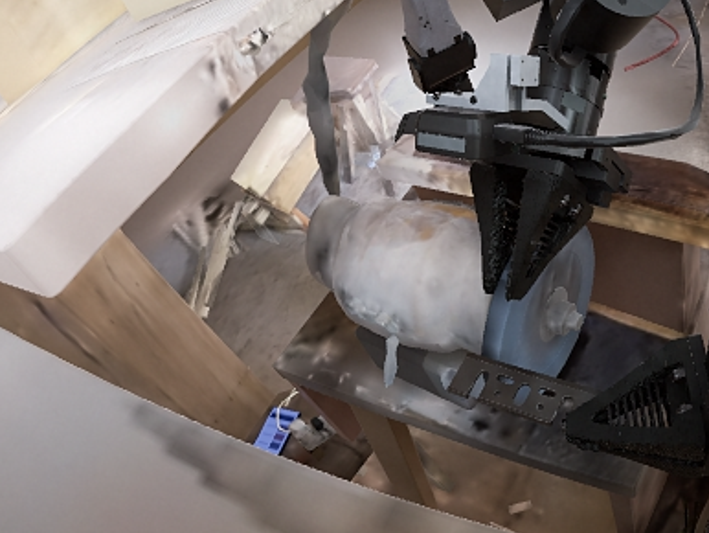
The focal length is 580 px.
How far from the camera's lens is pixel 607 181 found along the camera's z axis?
309 millimetres

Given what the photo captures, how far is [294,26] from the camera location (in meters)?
0.24

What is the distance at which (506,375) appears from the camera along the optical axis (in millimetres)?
343

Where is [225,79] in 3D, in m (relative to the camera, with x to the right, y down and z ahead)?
(-0.051, -0.073, 0.218)

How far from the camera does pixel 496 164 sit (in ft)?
1.10

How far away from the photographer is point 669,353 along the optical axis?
283 mm

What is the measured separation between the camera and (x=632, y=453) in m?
0.28

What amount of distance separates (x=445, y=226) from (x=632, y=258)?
0.507 ft

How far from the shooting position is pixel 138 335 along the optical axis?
1.15 m

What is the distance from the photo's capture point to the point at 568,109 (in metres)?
0.32

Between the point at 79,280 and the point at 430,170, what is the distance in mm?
800

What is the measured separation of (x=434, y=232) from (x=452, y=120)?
143 mm

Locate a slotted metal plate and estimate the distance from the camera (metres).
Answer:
(472, 366), 0.358 metres

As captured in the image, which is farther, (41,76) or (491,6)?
(41,76)

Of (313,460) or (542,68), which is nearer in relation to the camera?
(542,68)

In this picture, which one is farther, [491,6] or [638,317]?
[638,317]

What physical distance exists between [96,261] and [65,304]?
0.10m

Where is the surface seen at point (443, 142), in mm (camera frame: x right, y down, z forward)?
(45, -63, 288)
